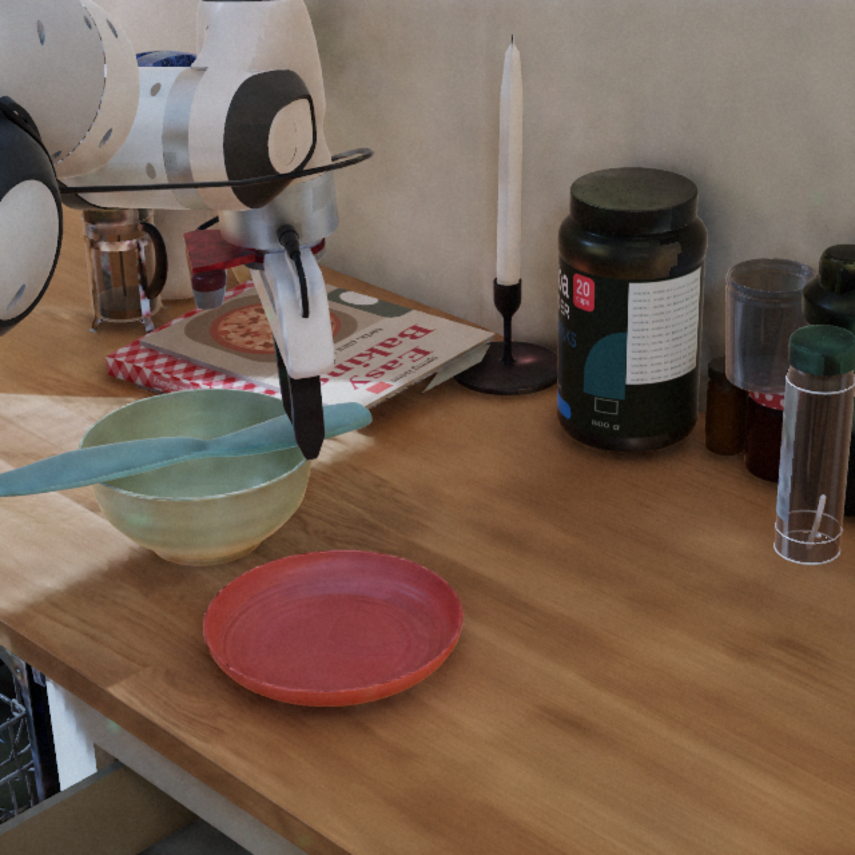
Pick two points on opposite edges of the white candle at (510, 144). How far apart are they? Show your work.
Real size ≈ 24.0 cm
Opposite edges: (508, 285), (512, 34)
Size in the image = √((512 − 508)² + (285 − 34)²) = 251 px
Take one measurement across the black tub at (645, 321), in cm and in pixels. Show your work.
Real size ≈ 12.6 cm
Opposite edges: (558, 331), (701, 335)
Size in the image = √((701 − 558)² + (335 − 331)²) = 143 px
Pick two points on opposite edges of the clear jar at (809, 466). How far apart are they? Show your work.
Real size ≈ 5.3 cm
Opposite edges: (780, 464), (848, 469)
Size in the image = √((848 − 780)² + (469 − 464)²) = 68 px
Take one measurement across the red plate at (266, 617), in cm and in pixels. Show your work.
Real size ≈ 19.5 cm
Opposite edges: (203, 628), (461, 628)
Size in the image = 461 − 203 = 258 px
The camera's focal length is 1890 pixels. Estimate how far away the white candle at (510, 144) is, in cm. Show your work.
Distance from the camera = focal length × real size / size in the image = 1890 × 24.0 / 251 = 180.7 cm
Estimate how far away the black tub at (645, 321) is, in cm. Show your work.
Distance from the camera = focal length × real size / size in the image = 1890 × 12.6 / 143 = 166.5 cm
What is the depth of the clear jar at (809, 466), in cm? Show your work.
Distance from the camera = focal length × real size / size in the image = 1890 × 5.3 / 68 = 147.3 cm
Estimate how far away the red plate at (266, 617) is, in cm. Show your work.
Distance from the camera = focal length × real size / size in the image = 1890 × 19.5 / 258 = 142.8 cm
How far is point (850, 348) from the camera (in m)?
1.44
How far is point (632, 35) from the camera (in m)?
1.68
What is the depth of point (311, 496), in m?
1.65
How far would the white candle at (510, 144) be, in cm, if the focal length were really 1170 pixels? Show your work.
Distance from the camera = focal length × real size / size in the image = 1170 × 24.0 / 251 = 111.9 cm
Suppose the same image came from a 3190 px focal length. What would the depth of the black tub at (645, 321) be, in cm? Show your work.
Distance from the camera = focal length × real size / size in the image = 3190 × 12.6 / 143 = 281.1 cm
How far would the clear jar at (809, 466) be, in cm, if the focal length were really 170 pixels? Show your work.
Distance from the camera = focal length × real size / size in the image = 170 × 5.3 / 68 = 13.2 cm
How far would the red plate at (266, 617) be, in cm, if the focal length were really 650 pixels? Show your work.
Distance from the camera = focal length × real size / size in the image = 650 × 19.5 / 258 = 49.1 cm
